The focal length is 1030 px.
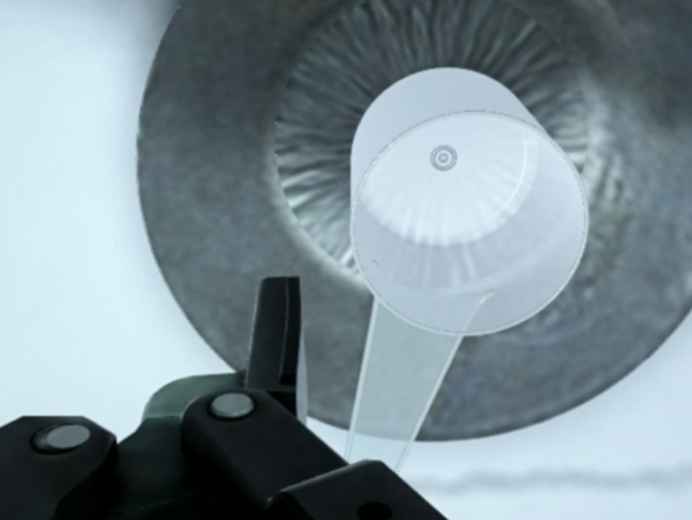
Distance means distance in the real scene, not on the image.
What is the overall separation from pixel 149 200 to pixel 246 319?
0.04 meters

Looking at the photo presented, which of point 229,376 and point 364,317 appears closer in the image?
point 229,376

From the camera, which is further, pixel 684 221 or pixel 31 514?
pixel 684 221

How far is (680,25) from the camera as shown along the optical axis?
218 millimetres

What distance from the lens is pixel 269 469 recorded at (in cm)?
10.3

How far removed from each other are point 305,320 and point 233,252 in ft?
0.08

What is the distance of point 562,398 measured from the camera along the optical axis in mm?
247

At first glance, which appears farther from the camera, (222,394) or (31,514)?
(222,394)

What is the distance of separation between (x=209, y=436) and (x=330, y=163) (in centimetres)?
14.5

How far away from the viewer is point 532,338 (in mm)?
254

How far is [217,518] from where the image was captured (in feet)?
0.37

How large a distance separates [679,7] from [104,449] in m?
0.16

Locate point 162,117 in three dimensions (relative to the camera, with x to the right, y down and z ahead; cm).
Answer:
(-4.0, -3.1, 22.1)

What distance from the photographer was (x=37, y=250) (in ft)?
0.84

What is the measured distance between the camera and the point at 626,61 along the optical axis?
234 mm

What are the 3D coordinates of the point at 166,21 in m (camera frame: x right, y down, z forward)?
(-0.041, -0.055, 0.236)

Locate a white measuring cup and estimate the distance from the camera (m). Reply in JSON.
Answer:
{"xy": [469, 254], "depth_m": 0.248}

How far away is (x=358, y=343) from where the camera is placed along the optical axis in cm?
25.6
